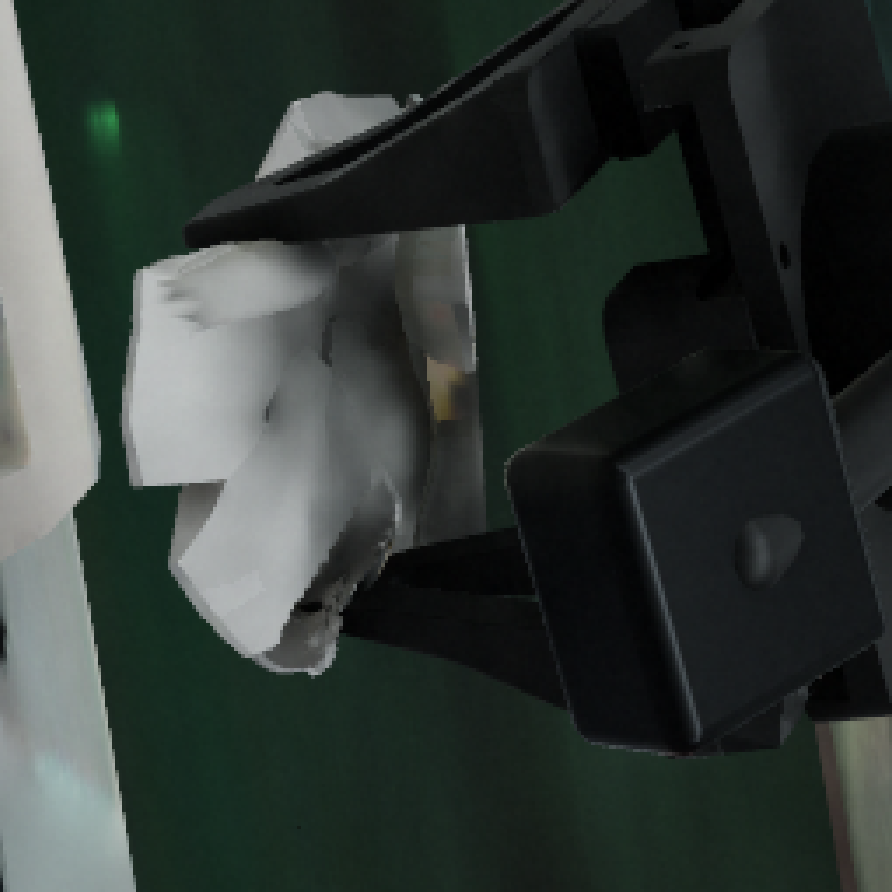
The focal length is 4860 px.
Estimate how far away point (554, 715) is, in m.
1.118
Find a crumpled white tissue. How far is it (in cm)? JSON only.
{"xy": [355, 411], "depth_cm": 75.6}
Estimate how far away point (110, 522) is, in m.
0.936
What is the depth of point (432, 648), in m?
0.739
